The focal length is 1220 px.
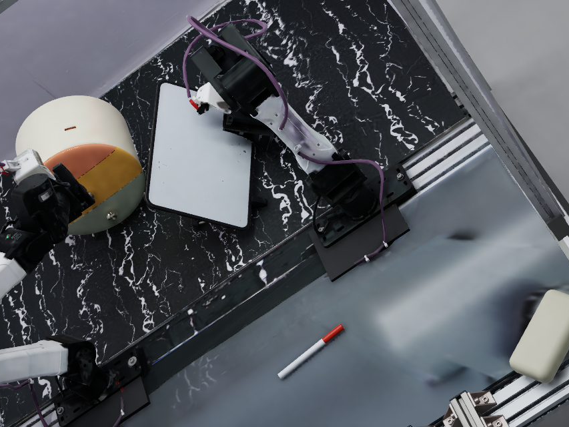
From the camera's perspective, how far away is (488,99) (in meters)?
1.795

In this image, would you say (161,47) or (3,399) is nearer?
(3,399)

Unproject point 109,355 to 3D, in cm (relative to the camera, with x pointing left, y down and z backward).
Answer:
(34.2, 27.8, -239.1)

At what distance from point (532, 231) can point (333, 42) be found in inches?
27.47

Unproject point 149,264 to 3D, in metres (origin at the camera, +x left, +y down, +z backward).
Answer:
(0.273, 0.103, -2.465)

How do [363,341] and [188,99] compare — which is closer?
[363,341]

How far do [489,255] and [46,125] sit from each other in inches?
37.25

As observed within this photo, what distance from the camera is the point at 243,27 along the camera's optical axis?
2.699 metres

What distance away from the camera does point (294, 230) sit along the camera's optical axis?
7.570 feet

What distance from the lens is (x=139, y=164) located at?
8.096 ft

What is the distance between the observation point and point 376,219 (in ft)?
7.252

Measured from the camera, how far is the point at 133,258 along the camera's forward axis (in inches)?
98.37

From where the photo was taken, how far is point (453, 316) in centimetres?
202.4

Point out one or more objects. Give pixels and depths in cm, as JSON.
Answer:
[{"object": "marker", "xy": [329, 335], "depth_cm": 212.4}]

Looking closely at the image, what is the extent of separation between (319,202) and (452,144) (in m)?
0.278

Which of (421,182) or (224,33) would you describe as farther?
(421,182)

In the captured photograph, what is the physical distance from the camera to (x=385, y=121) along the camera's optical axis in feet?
7.646

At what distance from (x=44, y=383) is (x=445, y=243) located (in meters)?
0.877
